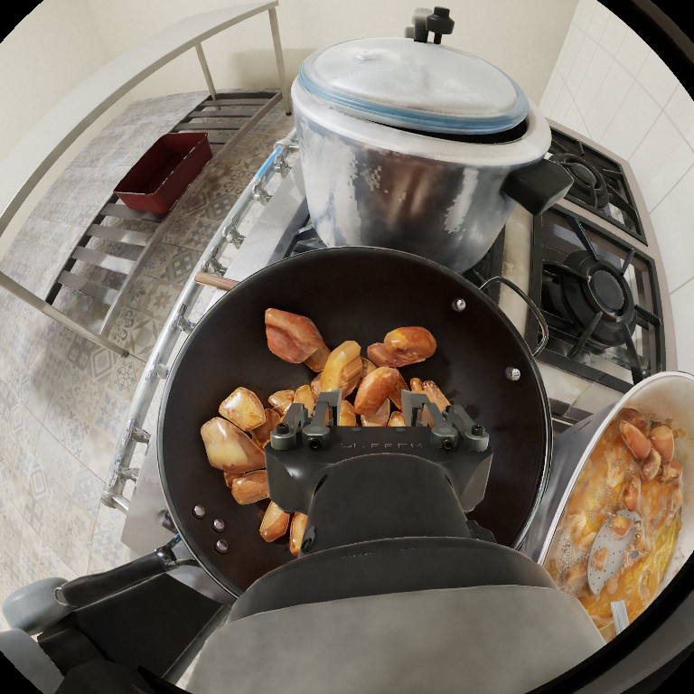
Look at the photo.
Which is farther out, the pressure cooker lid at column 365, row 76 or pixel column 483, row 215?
The more distant is pixel column 483, row 215.
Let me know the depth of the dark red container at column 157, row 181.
Close to 132.1 cm.
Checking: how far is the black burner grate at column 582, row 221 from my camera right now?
It's 42.4 cm away.
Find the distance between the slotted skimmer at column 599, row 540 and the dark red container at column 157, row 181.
I get 201.4 cm.
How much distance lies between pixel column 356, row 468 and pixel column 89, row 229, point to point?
195.7 cm or so.
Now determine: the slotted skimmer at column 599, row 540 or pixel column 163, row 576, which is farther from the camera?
Probably pixel column 163, row 576.
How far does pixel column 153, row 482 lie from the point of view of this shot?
Around 31.5 cm.
